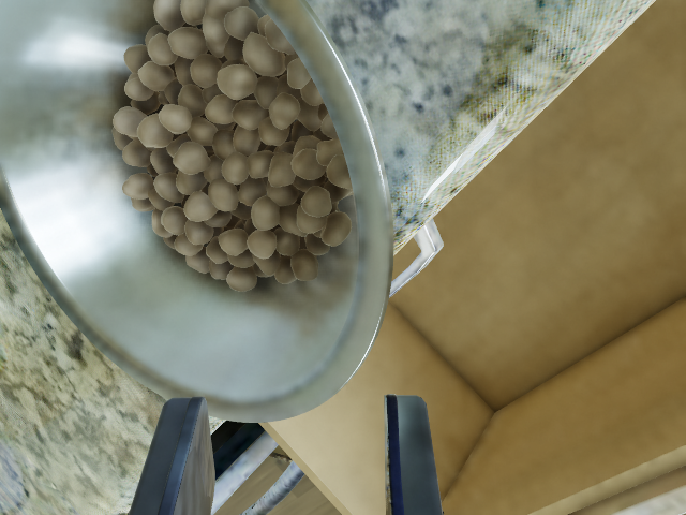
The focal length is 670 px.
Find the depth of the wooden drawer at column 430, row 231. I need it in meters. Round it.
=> 0.32 m
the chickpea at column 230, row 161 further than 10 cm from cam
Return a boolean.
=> true
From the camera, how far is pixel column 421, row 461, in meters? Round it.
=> 0.09 m
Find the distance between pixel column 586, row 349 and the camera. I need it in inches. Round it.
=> 27 in
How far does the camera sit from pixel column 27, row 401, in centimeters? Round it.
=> 38 cm
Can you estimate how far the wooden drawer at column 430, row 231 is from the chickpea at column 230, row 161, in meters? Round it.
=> 0.15 m
